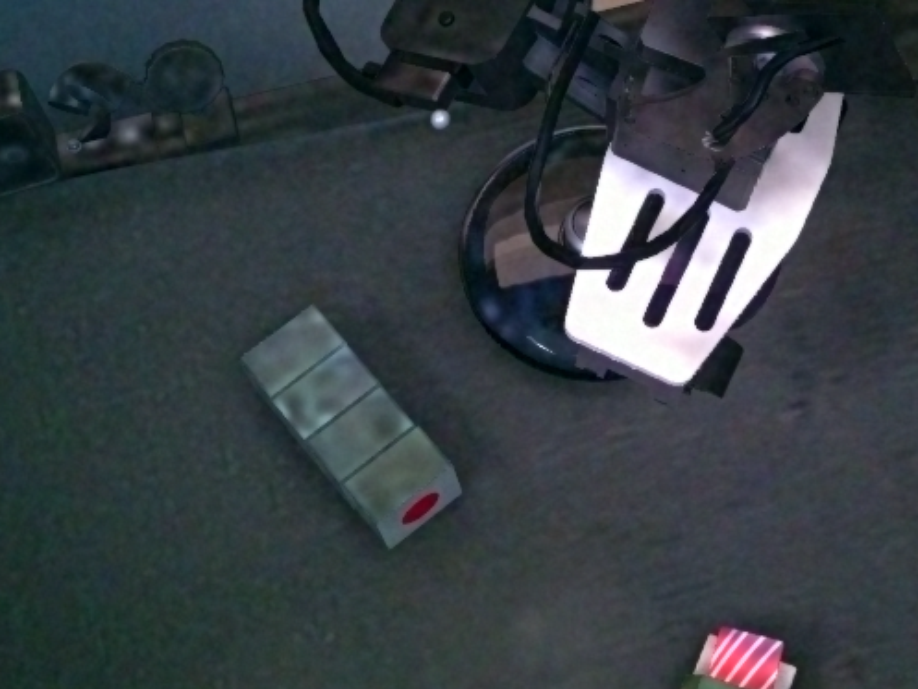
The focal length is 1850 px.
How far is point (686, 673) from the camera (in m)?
0.730
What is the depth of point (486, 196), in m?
0.783
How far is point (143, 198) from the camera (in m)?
0.794
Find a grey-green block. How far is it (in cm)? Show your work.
Pixel: (292, 361)
Endpoints: (258, 391), (334, 328)
Span in pixels = sqrt((334 - 258)^2 + (391 - 328)^2) = 99 px
Real span ≈ 3.9 cm
Distance from the camera = focal length * real span / span in pixels = 1850 * 3.9 / 99 = 72.9 cm
